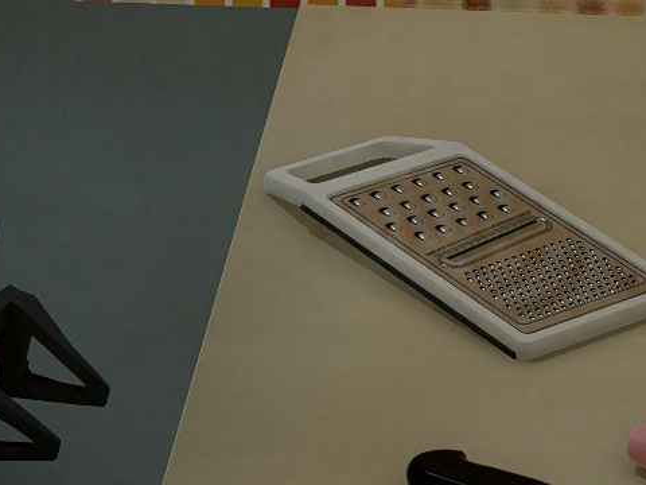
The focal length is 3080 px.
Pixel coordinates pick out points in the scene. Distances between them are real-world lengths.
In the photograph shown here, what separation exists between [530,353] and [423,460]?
151 mm

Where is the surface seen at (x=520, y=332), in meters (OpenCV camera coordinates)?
(0.101, 0.046, 1.579)

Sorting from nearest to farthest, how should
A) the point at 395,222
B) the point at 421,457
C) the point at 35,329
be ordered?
the point at 421,457
the point at 395,222
the point at 35,329

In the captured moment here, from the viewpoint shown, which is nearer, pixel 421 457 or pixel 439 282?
pixel 421 457

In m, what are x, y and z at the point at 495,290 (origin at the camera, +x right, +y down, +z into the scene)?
(0.091, 0.025, 1.618)

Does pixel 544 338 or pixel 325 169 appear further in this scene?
pixel 325 169

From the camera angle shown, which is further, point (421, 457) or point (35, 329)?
point (35, 329)

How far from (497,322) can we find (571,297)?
51 millimetres

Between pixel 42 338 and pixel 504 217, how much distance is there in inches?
12.50

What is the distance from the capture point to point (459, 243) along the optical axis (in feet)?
5.448

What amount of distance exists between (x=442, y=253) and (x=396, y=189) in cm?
7.6

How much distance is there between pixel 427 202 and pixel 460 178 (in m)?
0.036

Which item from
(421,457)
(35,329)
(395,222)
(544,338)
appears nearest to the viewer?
(421,457)

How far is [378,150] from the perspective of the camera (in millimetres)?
1790

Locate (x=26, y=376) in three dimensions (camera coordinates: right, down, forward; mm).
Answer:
(-180, 81, 1873)

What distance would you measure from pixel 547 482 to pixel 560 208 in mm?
300

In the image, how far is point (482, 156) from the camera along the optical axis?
1.747 metres

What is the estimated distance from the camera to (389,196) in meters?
1.705

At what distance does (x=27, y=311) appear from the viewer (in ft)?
6.046

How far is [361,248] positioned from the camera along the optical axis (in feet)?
5.468

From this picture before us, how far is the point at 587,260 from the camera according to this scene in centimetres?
164.9

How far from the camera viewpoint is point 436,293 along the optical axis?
1620mm

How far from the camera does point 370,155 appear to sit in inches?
70.42
